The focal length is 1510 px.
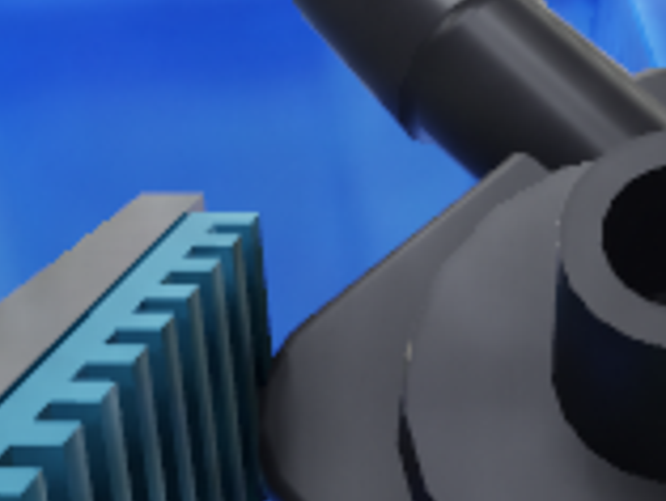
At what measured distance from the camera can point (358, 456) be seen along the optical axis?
0.278 feet

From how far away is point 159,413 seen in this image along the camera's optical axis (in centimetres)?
7.2

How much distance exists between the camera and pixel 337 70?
0.54m

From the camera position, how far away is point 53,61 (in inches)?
21.29

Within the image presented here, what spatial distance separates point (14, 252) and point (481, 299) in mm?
503

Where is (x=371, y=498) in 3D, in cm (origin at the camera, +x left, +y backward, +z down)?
(-0.2, -8.3, 1.4)

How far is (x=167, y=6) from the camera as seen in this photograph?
532 millimetres

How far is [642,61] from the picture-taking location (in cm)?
43.3

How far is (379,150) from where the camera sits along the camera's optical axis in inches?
21.72

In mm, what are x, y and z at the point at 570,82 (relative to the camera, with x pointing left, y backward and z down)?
(-15, -93, -10)

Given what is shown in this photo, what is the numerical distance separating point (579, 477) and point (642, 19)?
38.4cm

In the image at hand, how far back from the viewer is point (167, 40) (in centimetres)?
53.7

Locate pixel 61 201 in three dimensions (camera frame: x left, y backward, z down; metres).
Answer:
(0.094, -0.563, -0.017)

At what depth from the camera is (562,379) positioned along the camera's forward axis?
7.6 cm

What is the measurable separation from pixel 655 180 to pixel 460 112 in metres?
0.03
